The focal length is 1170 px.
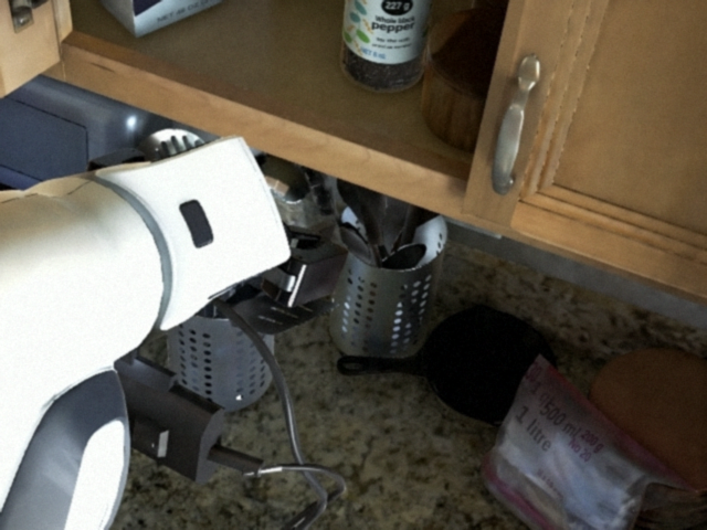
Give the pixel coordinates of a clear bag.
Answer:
[539,470]

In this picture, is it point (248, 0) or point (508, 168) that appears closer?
point (508, 168)

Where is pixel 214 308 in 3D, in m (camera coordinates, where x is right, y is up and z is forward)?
(-0.148, -0.046, 1.243)

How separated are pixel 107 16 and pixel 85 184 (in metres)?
0.470

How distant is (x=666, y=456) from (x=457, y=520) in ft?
0.756

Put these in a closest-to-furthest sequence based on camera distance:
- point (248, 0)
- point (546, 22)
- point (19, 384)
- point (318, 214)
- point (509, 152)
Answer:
point (19, 384), point (546, 22), point (509, 152), point (248, 0), point (318, 214)

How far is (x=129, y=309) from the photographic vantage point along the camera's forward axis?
0.504m

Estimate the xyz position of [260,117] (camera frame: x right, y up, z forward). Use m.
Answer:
(-0.071, 0.112, 0.888)

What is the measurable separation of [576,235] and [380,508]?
53.7cm

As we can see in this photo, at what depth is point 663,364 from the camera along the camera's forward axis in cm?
130.4

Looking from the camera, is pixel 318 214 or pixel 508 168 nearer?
pixel 508 168

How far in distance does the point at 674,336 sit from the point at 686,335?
1.3 cm

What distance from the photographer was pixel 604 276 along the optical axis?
4.319ft

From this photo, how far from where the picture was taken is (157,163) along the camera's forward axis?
1.734ft

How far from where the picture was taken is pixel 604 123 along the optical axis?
74.7 cm

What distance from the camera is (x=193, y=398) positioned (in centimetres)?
58.7

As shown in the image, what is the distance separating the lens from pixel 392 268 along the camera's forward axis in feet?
4.160

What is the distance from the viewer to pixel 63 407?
0.463m
